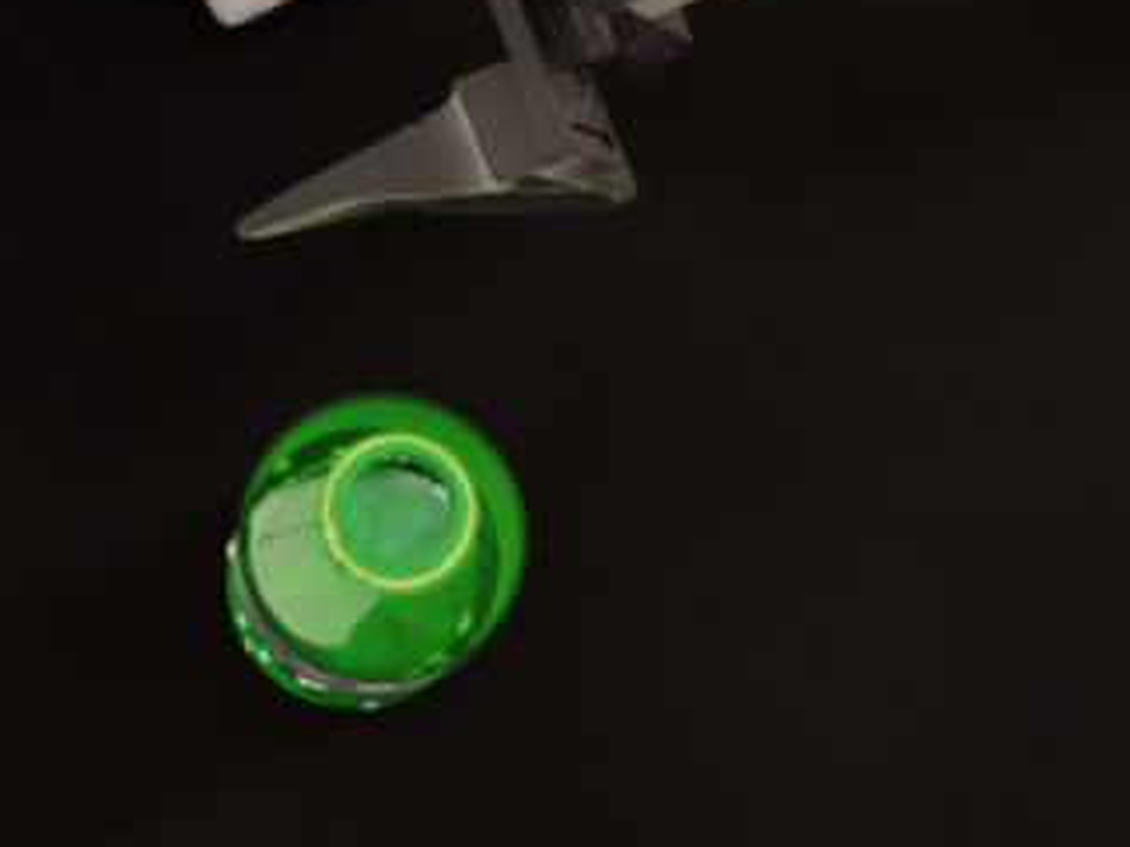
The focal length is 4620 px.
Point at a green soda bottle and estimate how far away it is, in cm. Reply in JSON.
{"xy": [421, 537], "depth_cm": 108.9}
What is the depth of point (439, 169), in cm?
88.6
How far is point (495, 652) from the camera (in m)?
1.149
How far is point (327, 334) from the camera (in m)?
1.163
